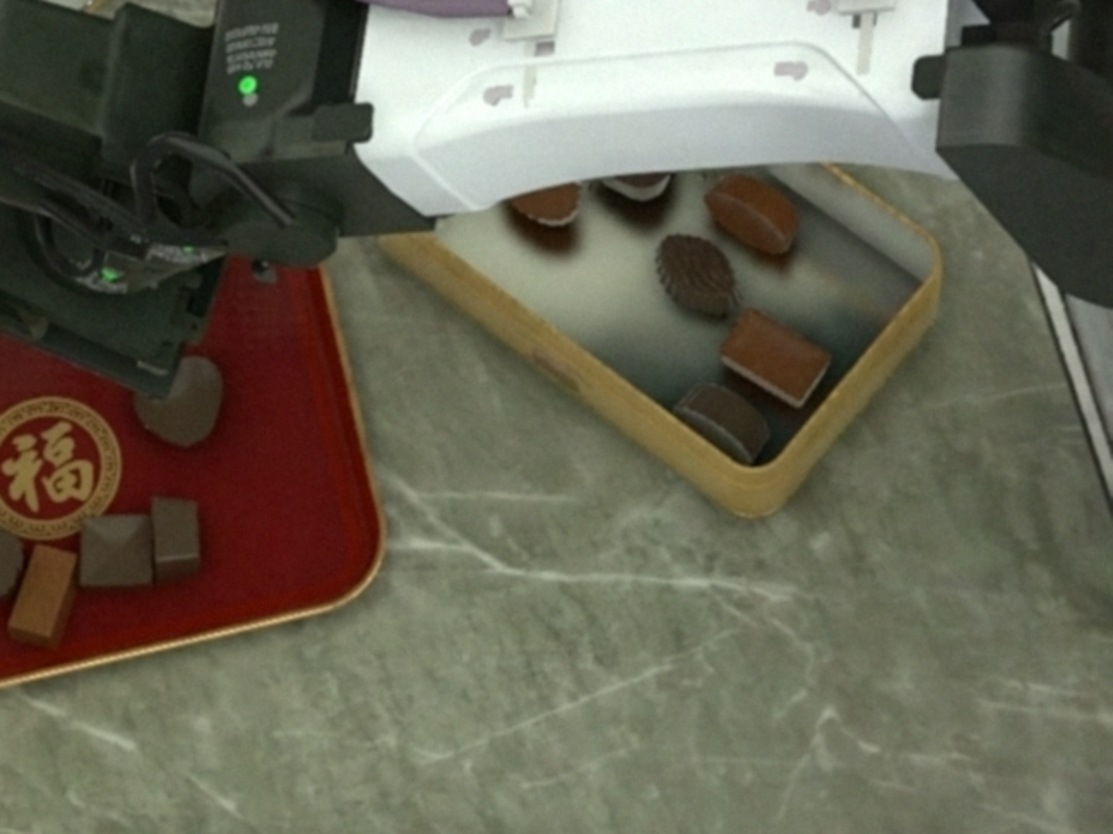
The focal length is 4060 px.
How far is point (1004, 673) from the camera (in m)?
1.460
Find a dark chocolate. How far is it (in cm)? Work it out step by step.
Pixel: (692, 257)
Edge pixels: (655, 267), (739, 281)
Size in pixels = sqrt((739 - 655)^2 + (281 - 267)^2) = 85 px
Physical size: about 3.2 cm
Depth = focal length * physical size / size in pixels = 4060 * 3.2 / 85 = 152.8 cm
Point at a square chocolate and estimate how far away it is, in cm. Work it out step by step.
Pixel: (122, 554)
Edge pixels: (116, 515), (116, 592)
Size in pixels = 592 - 515 = 77 px
Physical size: about 2.8 cm
Depth = focal length * physical size / size in pixels = 4060 * 2.8 / 77 = 147.6 cm
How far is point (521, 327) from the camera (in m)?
1.495
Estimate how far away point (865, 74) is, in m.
1.074
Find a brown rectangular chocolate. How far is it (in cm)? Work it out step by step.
Pixel: (755, 346)
Edge pixels: (731, 330), (816, 382)
Size in pixels = sqrt((816 - 731)^2 + (382 - 330)^2) = 100 px
Physical size: about 3.7 cm
Depth = focal length * physical size / size in pixels = 4060 * 3.7 / 100 = 150.2 cm
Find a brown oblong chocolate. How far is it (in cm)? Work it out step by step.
Pixel: (743, 211)
Edge pixels: (714, 184), (792, 236)
Size in pixels = sqrt((792 - 714)^2 + (236 - 184)^2) = 94 px
Physical size: about 3.5 cm
Depth = focal length * physical size / size in pixels = 4060 * 3.5 / 94 = 151.2 cm
